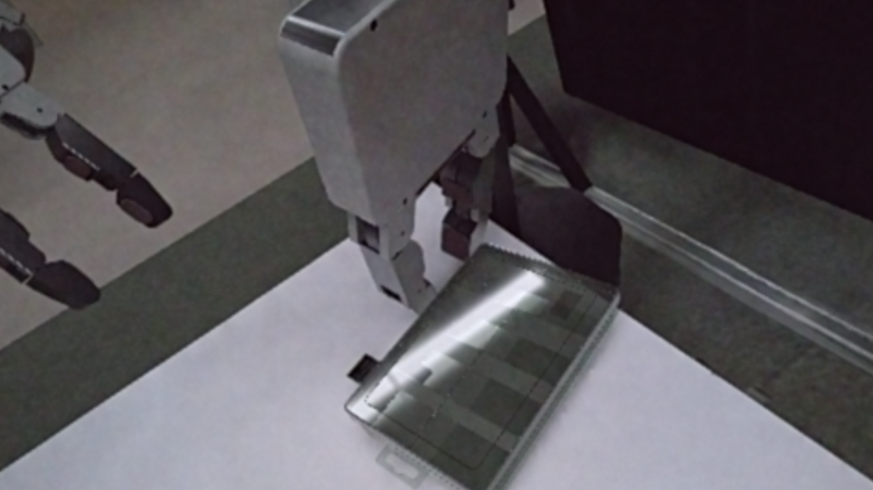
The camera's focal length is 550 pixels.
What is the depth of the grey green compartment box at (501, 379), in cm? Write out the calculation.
Real span ≈ 13.7 cm
Edge pixels: (414, 322), (555, 414)
Apparent span = √((555 − 414)² + (414 − 322)²) = 168 px
Distance = focal length × real span ÷ apparent span = 550 × 13.7 ÷ 168 = 44.9 cm
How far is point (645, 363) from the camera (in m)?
0.43
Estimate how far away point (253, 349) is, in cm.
55.0
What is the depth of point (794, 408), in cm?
105.2
